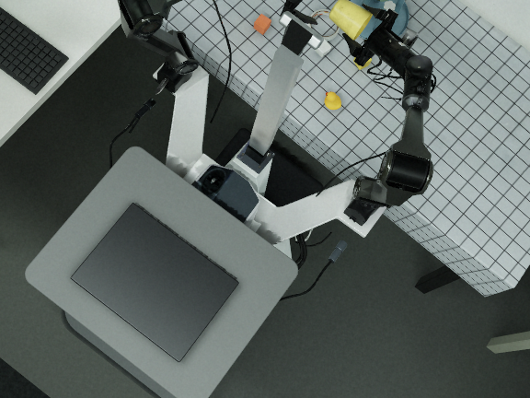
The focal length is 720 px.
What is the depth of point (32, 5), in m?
1.95
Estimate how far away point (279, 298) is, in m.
1.71
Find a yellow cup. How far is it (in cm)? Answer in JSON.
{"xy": [343, 9], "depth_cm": 167.3}
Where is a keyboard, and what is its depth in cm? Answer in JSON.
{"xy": [33, 62], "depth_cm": 190.0}
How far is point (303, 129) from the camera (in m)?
1.95
